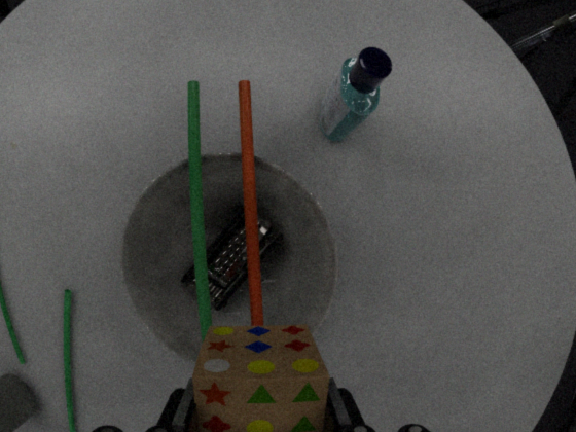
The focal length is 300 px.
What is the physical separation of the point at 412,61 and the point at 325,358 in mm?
333

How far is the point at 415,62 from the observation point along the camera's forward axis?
28.7cm

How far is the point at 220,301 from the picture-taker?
23.8cm

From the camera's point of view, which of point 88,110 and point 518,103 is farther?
point 518,103

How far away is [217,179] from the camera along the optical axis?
23.1 centimetres

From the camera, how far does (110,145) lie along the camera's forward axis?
26.0cm

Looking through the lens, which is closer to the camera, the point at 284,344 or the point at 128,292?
the point at 284,344

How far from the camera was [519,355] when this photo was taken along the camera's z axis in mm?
306

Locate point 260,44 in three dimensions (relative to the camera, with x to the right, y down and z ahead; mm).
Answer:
(-25, -177, 272)

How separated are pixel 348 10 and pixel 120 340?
444 millimetres

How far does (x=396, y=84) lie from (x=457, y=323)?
0.901 ft

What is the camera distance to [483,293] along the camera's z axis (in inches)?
11.69

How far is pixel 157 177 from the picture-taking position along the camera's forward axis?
185mm

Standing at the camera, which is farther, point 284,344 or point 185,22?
point 185,22

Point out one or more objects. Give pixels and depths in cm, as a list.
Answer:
- grey bottle (12,394): 21.1 cm
- puzzle cube (254,388): 10.3 cm
- teal sanitizer bottle (344,100): 19.6 cm
- orange straw (249,206): 18.2 cm
- green straw (200,226): 18.0 cm

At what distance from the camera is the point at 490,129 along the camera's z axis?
0.974 ft

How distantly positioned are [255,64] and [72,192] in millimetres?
237

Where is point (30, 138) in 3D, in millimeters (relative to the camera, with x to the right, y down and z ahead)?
(-302, -84, 249)
